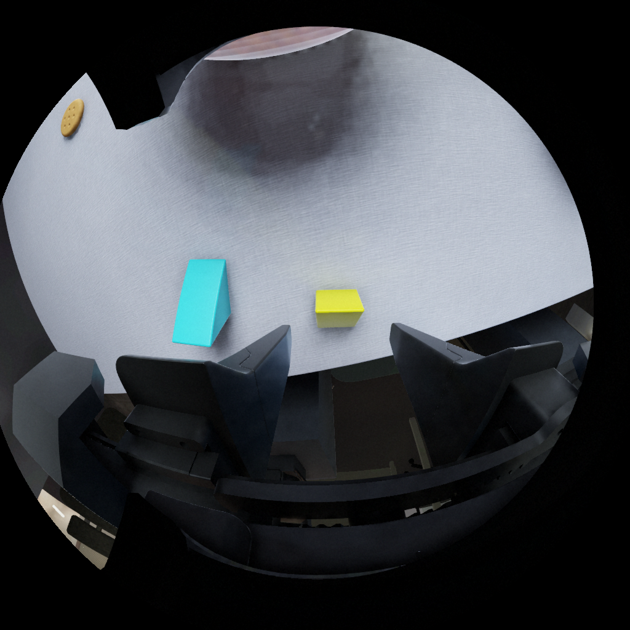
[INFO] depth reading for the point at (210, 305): 131 millimeters.
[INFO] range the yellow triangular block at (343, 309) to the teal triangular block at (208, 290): 83 millimeters.
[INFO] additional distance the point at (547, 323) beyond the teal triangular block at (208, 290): 142 millimeters.
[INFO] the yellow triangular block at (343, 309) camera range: 125 millimeters.
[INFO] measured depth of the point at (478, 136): 91 millimeters.
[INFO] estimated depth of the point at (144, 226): 126 millimeters.
